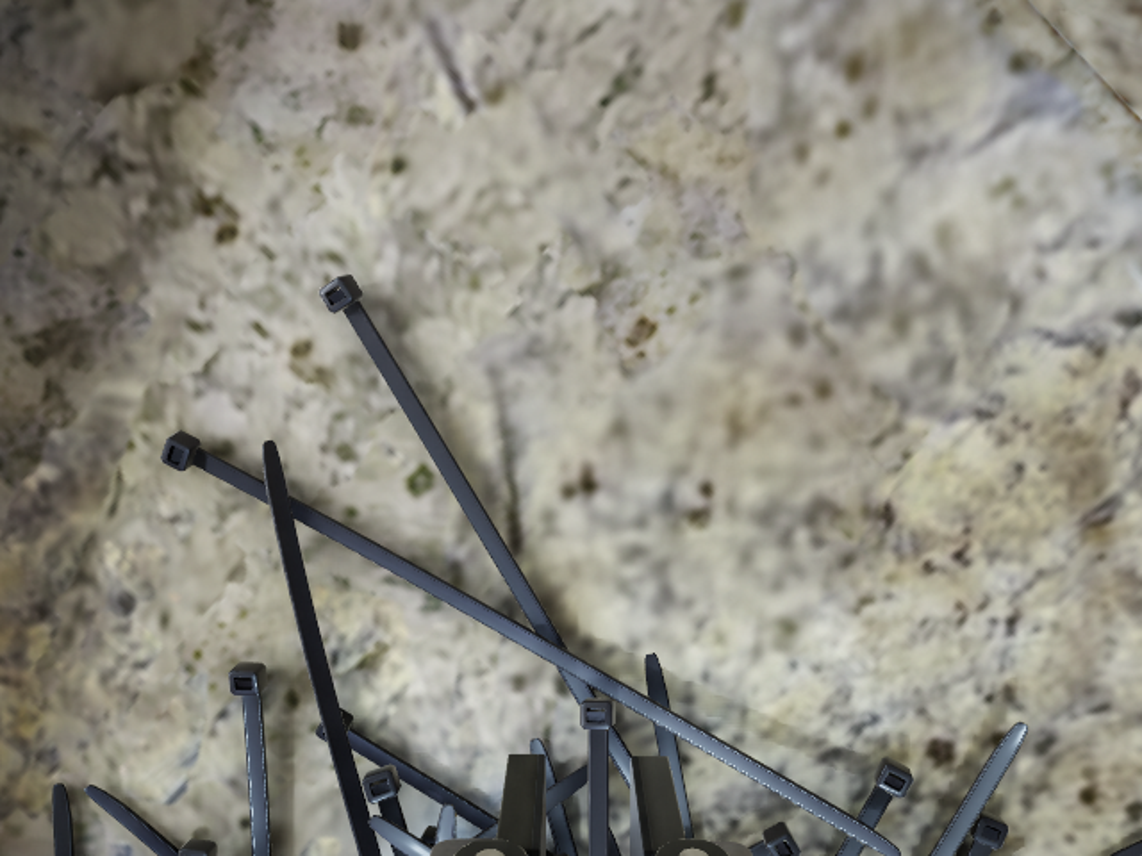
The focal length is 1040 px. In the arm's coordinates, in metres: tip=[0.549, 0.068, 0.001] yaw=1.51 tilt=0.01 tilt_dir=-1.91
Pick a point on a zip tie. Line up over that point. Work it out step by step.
Zip tie: at (600, 740)
Going straight down, the gripper lands at: (585, 716)
Error right in the picture ~ 0.003 m
Error up in the picture ~ 0.000 m
Picture right, in the arm's axes = (cos(yaw), sin(yaw)) = (cos(1.51), sin(1.51)) = (0.061, 0.998)
Picture up, in the arm's axes = (-sin(yaw), cos(yaw)) = (-0.998, 0.061)
Move = error right * picture right + error up * picture up = 0.003 * (0.061, 0.998) + 0.000 * (-0.998, 0.061) = (0.000, 0.003) m
Target = tip + move = (0.549, 0.068) + (0.000, 0.003) = (0.549, 0.071) m
Length of the move = sqrt(0.000**2 + 0.003**2) = 0.003 m
Already lined up (within 0.02 m)? 0.003 < 0.02, so yes
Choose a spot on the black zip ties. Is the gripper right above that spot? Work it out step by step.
Black zip ties: at (282, 510)
Going straight down, the gripper lands at: (585, 716)
Error right in the picture ~ -0.068 m
Error up in the picture ~ 0.051 m
Picture right, in the arm's axes = (cos(yaw), sin(yaw)) = (cos(1.51), sin(1.51)) = (0.061, 0.998)
Picture up, in the arm's axes = (-sin(yaw), cos(yaw)) = (-0.998, 0.061)
Move = error right * picture right + error up * picture up = -0.068 * (0.061, 0.998) + 0.051 * (-0.998, 0.061) = (-0.055, -0.065) m
Target = tip + move = (0.549, 0.068) + (-0.055, -0.065) = (0.494, 0.003) m
Length of the move = sqrt((-0.055)**2 + (-0.065)**2) = 0.085 m
Lined up (within 0.02 m)? 0.085 >= 0.02, so no
